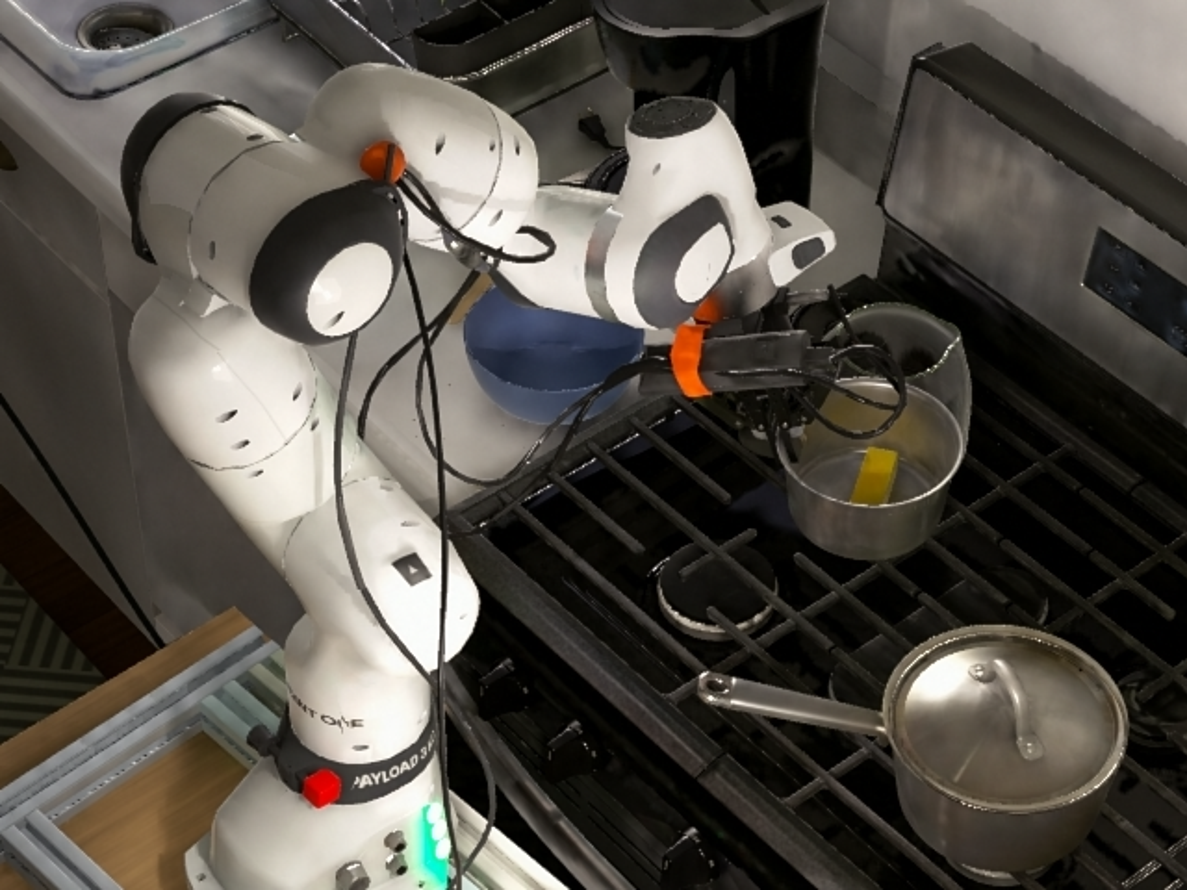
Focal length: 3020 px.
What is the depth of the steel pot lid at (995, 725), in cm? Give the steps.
Actual span: about 18.3 cm
Edges: (893, 725), (1123, 725)
Apparent span = 1123 - 893 = 230 px
Distance = focal length * actual span / apparent span = 3020 * 18.3 / 230 = 240.3 cm
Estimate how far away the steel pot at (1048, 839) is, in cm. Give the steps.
Actual span: about 20.1 cm
Edges: (1008, 632), (1008, 870)
Apparent span = 870 - 632 = 238 px
Distance = focal length * actual span / apparent span = 3020 * 20.1 / 238 = 255.1 cm
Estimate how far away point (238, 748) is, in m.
2.557
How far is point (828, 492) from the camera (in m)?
2.558
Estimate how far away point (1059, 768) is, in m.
2.372
